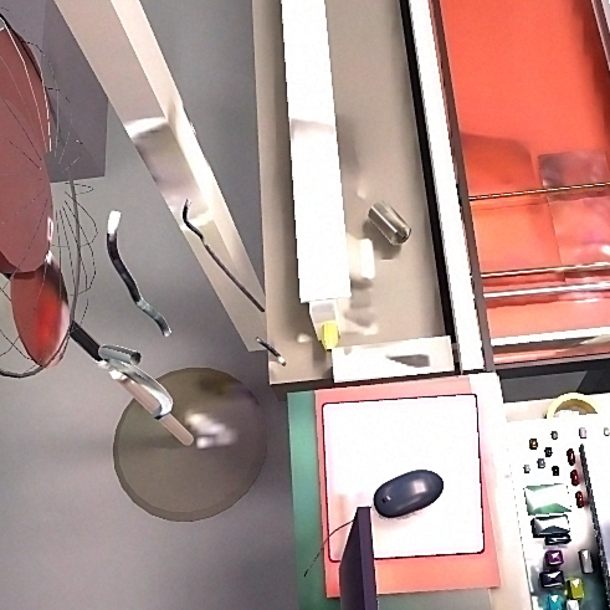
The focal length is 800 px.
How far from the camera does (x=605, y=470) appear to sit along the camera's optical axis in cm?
117.9

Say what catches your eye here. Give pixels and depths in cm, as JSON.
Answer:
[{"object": "computer mouse", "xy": [404, 491], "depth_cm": 122.0}, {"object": "yellow tape roll", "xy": [563, 400], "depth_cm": 136.2}]

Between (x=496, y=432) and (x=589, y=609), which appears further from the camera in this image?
(x=496, y=432)

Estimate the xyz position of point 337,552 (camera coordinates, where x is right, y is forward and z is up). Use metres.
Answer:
(0.050, 1.229, -0.387)

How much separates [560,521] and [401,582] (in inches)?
10.22

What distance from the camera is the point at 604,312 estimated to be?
1.532m

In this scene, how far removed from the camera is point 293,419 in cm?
133.5

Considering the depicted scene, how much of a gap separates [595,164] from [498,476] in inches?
30.02

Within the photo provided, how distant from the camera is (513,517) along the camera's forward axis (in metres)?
1.224

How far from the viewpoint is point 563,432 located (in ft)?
4.179

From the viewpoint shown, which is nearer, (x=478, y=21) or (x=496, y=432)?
(x=496, y=432)

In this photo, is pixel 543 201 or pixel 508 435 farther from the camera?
pixel 543 201

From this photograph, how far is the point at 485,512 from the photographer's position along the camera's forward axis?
1.227 metres

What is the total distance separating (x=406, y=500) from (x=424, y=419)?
0.146 metres

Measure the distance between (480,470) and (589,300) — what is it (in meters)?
0.489

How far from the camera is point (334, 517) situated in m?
1.252

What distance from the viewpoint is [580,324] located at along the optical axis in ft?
5.013

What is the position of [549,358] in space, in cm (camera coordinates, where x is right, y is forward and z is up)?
(47.0, 150.9, -10.2)
